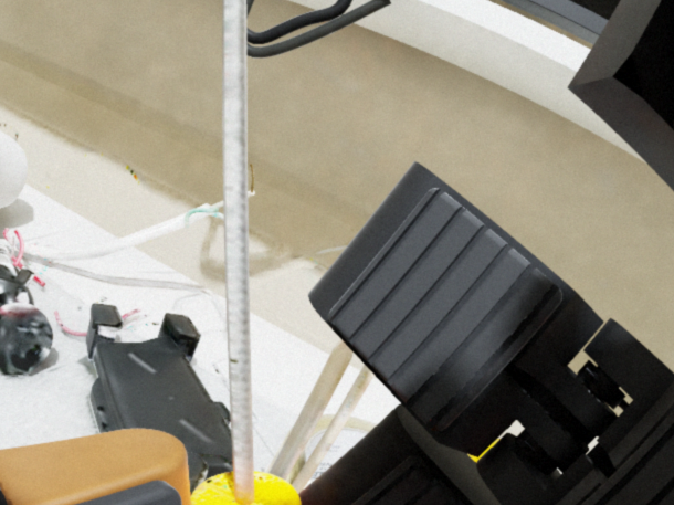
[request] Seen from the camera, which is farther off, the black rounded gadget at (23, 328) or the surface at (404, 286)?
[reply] The black rounded gadget at (23, 328)
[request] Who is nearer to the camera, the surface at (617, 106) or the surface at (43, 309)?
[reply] The surface at (617, 106)
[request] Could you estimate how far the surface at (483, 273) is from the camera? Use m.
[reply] 0.06 m
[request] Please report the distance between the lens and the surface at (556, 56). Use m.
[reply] 0.32 m
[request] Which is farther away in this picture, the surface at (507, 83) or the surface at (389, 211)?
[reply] The surface at (507, 83)
